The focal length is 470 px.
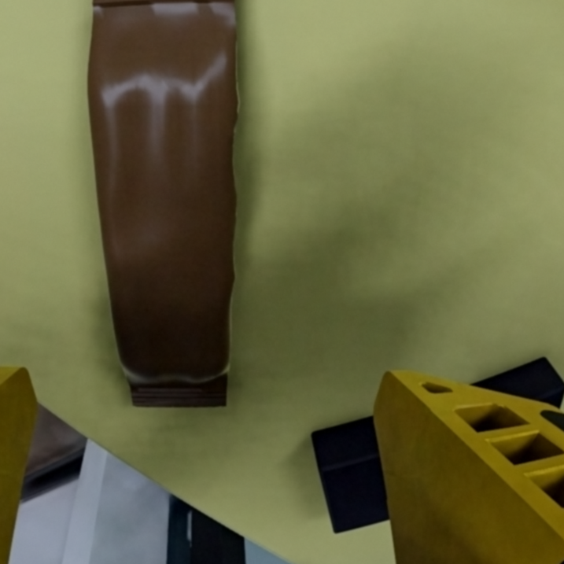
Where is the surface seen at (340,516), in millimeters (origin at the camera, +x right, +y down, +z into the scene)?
(37, 133, 246)

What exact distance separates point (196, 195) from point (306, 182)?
5.0 cm

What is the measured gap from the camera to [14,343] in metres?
0.185

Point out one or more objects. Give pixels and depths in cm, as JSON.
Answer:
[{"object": "brown wrapper", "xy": [142, 199], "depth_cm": 13.0}]

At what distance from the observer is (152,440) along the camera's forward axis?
22.9 centimetres

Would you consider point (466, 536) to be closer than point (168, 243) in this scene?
Yes

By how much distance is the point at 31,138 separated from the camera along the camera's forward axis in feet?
0.461

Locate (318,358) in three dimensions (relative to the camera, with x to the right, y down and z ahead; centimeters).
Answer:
(1.7, 3.4, 21.2)

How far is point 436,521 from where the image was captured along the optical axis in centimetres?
7.2

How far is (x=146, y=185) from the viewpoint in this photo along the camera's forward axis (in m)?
0.128

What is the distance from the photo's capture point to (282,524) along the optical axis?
293mm

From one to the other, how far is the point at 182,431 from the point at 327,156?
152mm

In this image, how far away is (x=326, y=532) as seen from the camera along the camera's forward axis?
0.308 meters

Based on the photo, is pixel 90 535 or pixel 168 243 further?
pixel 90 535

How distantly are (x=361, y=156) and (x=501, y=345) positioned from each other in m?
0.133

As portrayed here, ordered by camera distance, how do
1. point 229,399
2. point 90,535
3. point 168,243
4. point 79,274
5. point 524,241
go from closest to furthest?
point 168,243
point 79,274
point 524,241
point 229,399
point 90,535

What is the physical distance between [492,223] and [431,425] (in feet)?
0.447

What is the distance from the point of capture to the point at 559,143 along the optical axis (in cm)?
17.2
